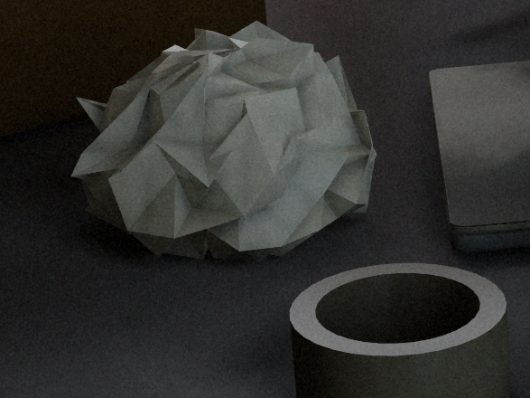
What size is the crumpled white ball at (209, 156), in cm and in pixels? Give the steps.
Actual size ≈ 16.7 cm
Endpoints: (96, 216), (348, 84)
Size in pixels = √((348 - 96)² + (216 - 84)²) = 284 px
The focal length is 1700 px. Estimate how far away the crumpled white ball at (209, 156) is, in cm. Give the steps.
Distance = focal length · actual size / size in pixels = 1700 · 16.7 / 284 = 100.0 cm
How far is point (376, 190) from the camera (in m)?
1.058
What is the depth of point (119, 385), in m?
0.832
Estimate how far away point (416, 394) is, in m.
0.742
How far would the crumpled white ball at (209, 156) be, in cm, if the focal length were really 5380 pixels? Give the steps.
Distance = focal length · actual size / size in pixels = 5380 · 16.7 / 284 = 316.4 cm
